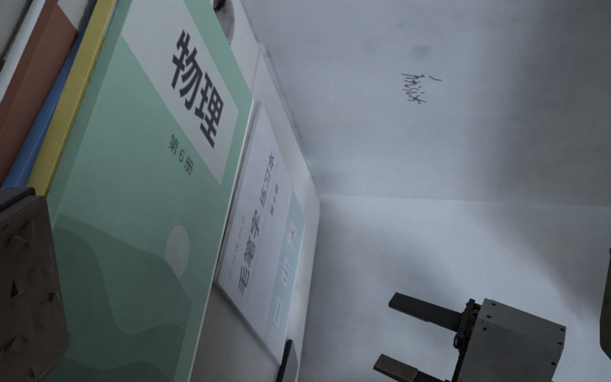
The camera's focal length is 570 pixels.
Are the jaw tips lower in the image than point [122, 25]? Yes.
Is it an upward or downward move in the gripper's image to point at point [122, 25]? Move up in the image.
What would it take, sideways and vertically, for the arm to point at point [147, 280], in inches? Shift it 3.8 inches to the left and 4.0 inches down.
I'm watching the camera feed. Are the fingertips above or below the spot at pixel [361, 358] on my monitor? In the 2D image, the fingertips are above the spot at pixel [361, 358].
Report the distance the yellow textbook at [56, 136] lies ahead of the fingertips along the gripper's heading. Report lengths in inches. Roughly 6.5 inches.
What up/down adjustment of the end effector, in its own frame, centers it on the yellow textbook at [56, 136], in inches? The TCP, moving up or down in the gripper's frame to center on the yellow textbook at [56, 136], needs to go 0.6 inches down.
